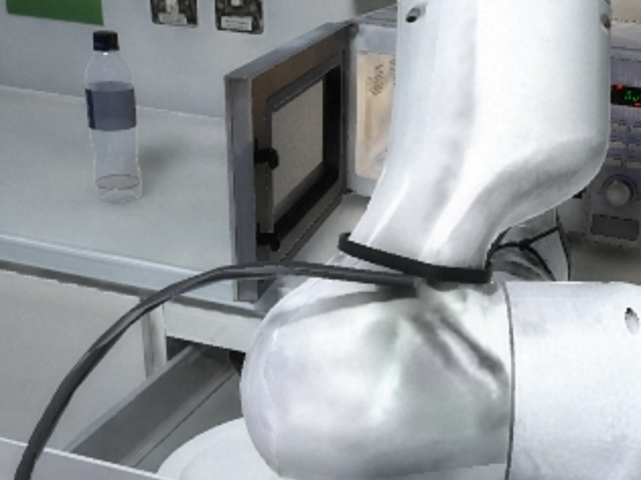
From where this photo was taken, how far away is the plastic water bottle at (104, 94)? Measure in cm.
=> 127.2 cm.
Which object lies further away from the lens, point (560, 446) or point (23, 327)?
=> Point (23, 327).
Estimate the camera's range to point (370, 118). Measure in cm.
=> 134.1 cm.
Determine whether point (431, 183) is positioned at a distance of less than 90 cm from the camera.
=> Yes.
